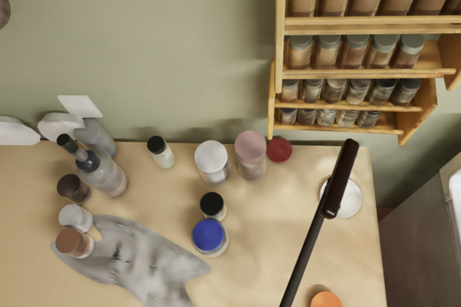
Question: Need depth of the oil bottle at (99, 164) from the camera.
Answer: It's about 104.5 centimetres away.

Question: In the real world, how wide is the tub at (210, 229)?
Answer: Around 10.0 centimetres, I'd say.

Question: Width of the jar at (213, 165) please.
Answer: Probably around 8.2 centimetres.

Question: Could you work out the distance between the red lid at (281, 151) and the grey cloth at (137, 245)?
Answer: I get 46.0 centimetres.

